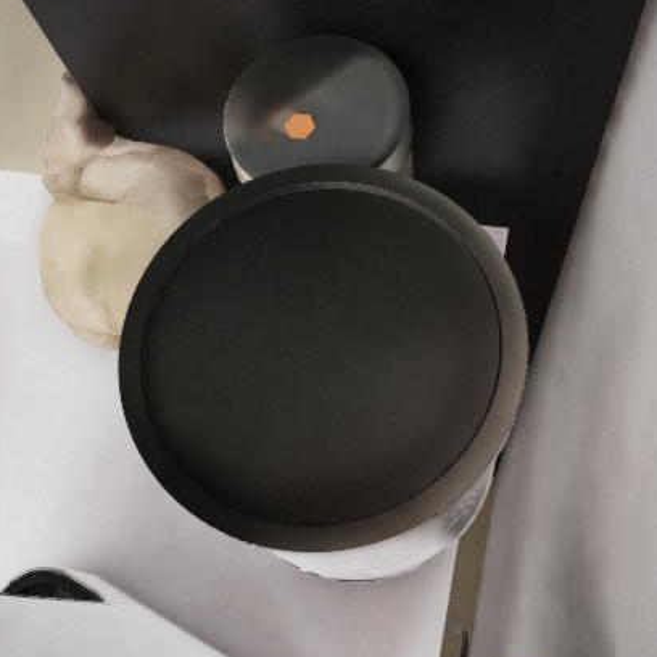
Q: The spot at 60,192 — depth?
A: roughly 0.493 metres
Q: what is distance of the spot at 52,166 to the camera
A: roughly 0.518 metres
Q: For this image, determine the depth of the spot at 165,372.
A: roughly 0.319 metres
Q: Depth reading at the spot at 298,84?
A: roughly 0.390 metres
Q: Can you estimate how far the spot at 559,411 is from the spot at 60,192?
A: roughly 0.343 metres
Q: Find the distance between the spot at 242,309 and the camera.
A: roughly 0.324 metres
